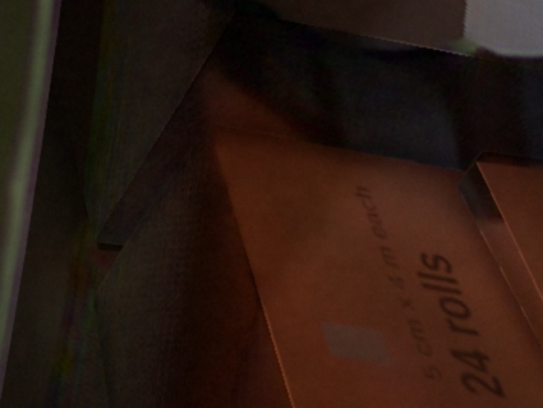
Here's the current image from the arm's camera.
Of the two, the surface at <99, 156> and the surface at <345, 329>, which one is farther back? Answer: The more distant is the surface at <99, 156>.
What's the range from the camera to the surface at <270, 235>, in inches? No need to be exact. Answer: It's roughly 14 in from the lens.
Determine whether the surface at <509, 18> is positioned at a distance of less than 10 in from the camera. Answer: no
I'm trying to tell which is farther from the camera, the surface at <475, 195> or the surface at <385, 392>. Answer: I think the surface at <475, 195>.
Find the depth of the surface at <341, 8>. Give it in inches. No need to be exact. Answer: That's 14 in.
